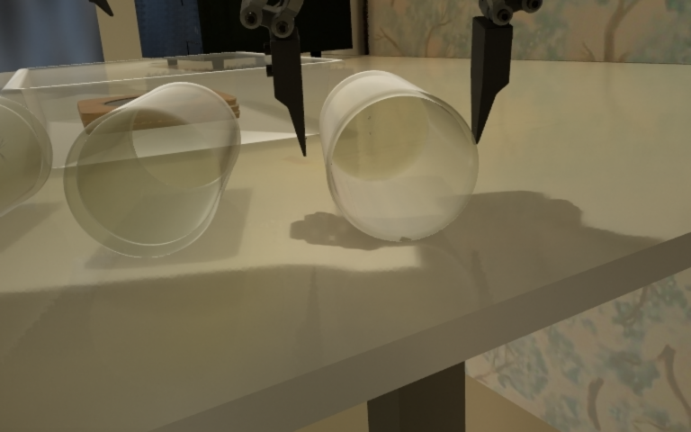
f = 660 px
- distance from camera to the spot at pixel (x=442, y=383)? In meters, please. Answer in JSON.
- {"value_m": 0.35}
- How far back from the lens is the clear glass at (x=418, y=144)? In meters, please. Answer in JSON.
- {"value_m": 0.38}
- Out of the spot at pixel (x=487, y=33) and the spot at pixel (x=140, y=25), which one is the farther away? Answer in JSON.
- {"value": "spot at pixel (x=140, y=25)"}
